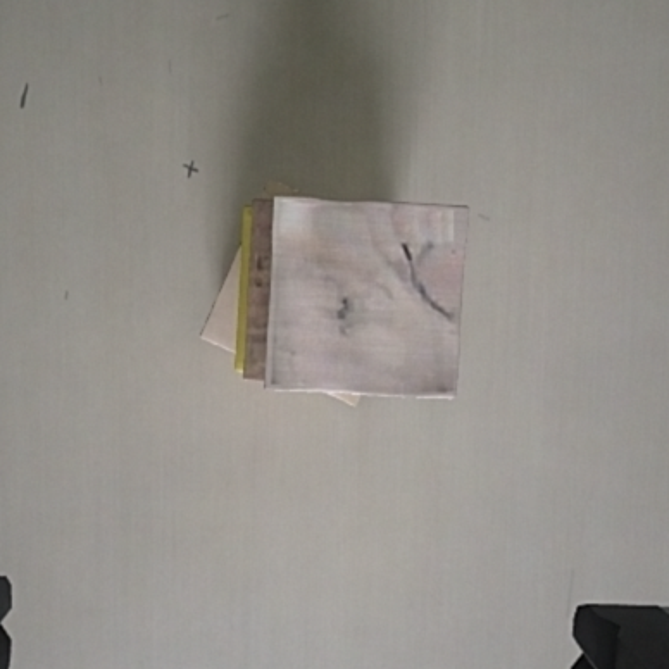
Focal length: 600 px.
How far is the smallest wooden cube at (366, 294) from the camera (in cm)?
12.4
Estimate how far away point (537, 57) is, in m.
0.352
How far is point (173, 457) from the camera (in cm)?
36.1
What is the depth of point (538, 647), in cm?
36.8
